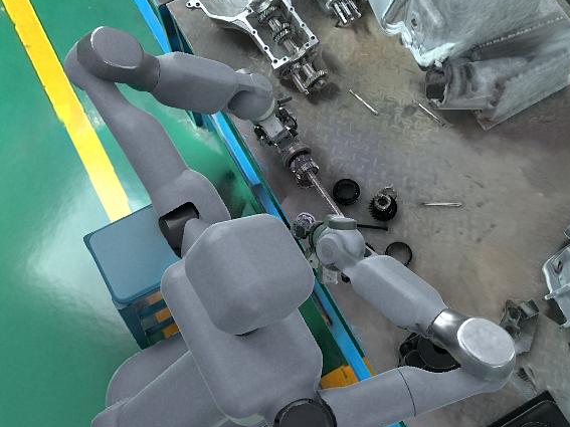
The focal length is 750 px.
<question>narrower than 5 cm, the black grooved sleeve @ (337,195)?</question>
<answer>nope</answer>
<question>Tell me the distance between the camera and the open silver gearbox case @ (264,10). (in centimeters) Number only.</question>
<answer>194</answer>
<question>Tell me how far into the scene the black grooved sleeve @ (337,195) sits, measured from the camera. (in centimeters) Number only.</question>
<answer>185</answer>
